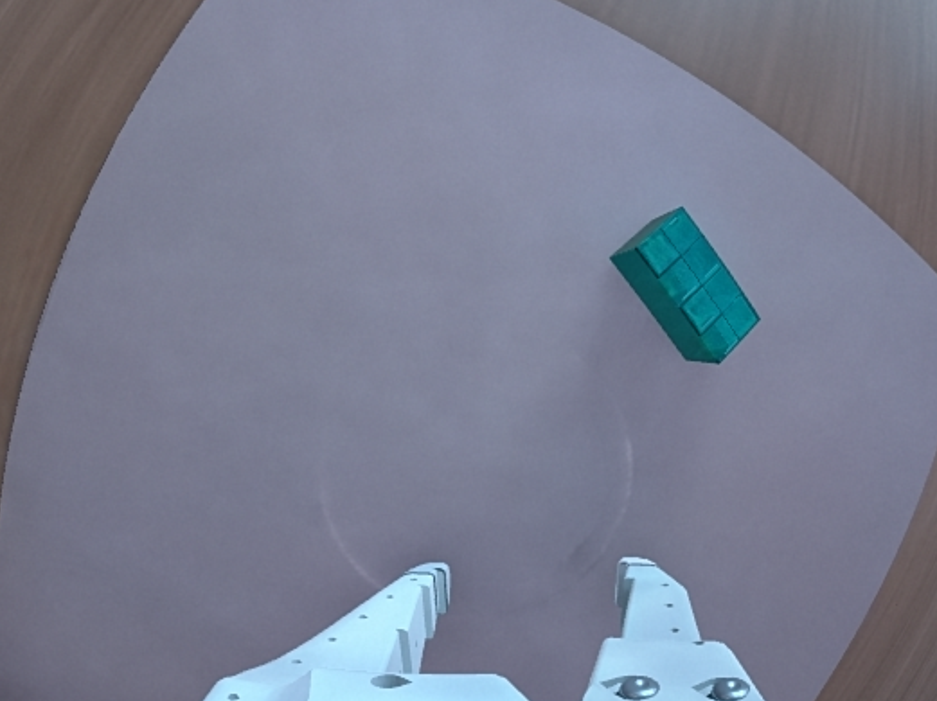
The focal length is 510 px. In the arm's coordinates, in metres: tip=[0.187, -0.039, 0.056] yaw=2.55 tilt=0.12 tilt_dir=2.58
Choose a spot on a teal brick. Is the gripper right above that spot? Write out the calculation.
Teal brick: pixel (678, 290)
Where the gripper would land: (489, 532)
Offset right in the image ~ 0.048 m
Offset up in the image ~ 0.071 m
Image right, in the arm's axes = (cos(yaw), sin(yaw)) = (cos(2.55), sin(2.55)) = (-0.830, 0.558)
Image up, in the arm's axes = (-sin(yaw), cos(yaw)) = (-0.558, -0.830)
Move = offset right * image right + offset up * image up = 0.048 * (-0.830, 0.558) + 0.071 * (-0.558, -0.830) = (-0.079, -0.032) m
Goal = tip + move = (0.187, -0.039) + (-0.079, -0.032) = (0.108, -0.071) m
Distance to move = sqrt((-0.079)**2 + (-0.032)**2) = 0.085 m
Lined up (within 0.02 m)? 0.085 >= 0.02, so no
